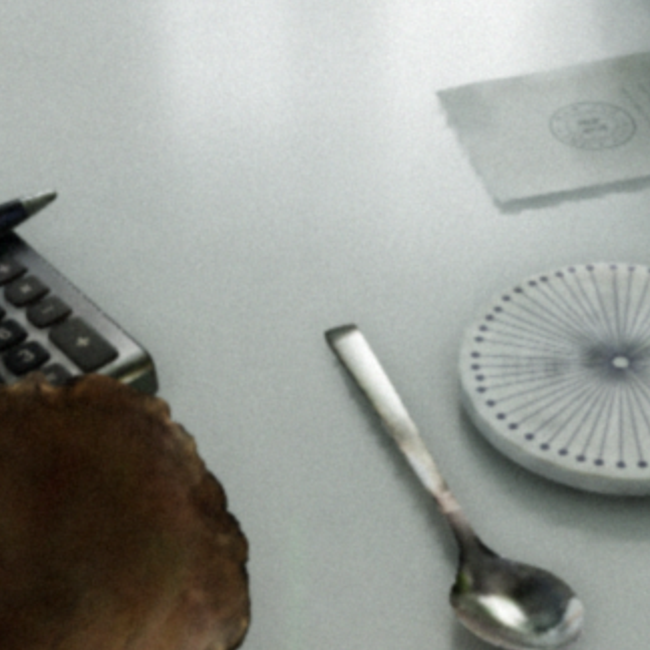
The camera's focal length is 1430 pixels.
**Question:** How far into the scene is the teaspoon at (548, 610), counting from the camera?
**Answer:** 15.5 inches

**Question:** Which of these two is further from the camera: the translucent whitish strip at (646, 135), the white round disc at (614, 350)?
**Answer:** the translucent whitish strip

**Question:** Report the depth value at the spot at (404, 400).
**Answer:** 18.5 inches

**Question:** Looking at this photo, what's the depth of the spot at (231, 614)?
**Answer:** 13.8 inches

